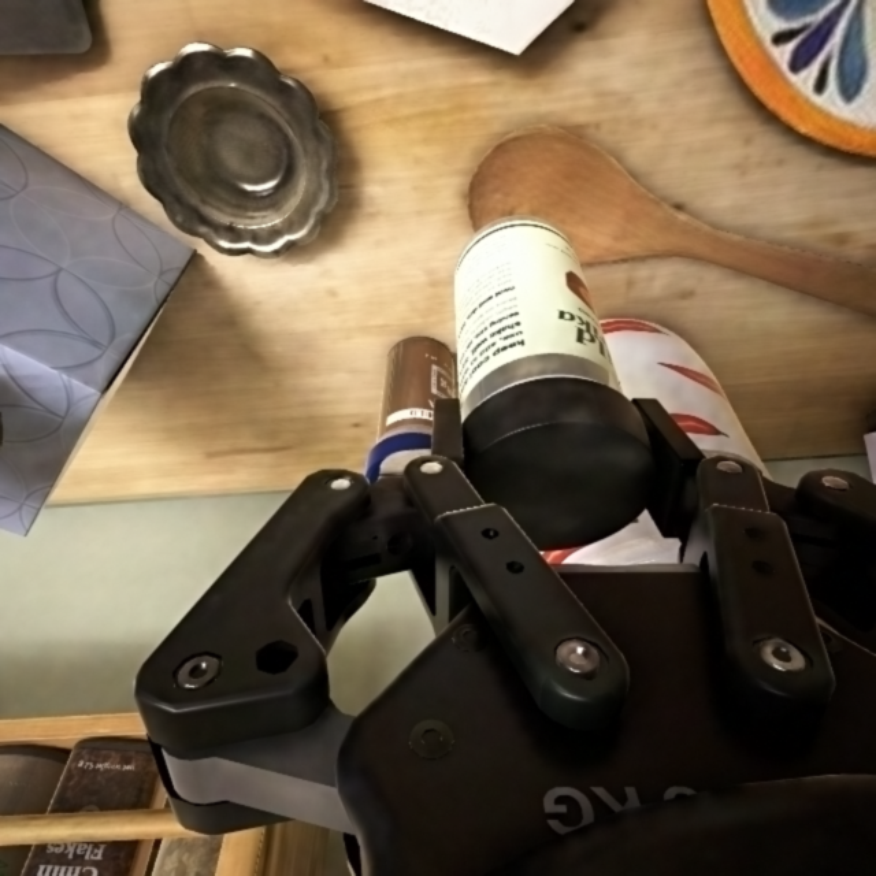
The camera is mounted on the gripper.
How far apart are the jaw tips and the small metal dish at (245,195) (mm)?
about 215 mm
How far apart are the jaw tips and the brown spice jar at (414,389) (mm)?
about 157 mm
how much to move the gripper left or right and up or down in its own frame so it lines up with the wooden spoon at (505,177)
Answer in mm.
6 mm to the right, then 56 mm up
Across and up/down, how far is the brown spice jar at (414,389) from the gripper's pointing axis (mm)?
41 mm to the left, then 48 mm down
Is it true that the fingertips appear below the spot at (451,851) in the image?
no
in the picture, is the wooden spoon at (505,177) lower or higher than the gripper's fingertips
higher
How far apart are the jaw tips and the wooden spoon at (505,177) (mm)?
about 174 mm
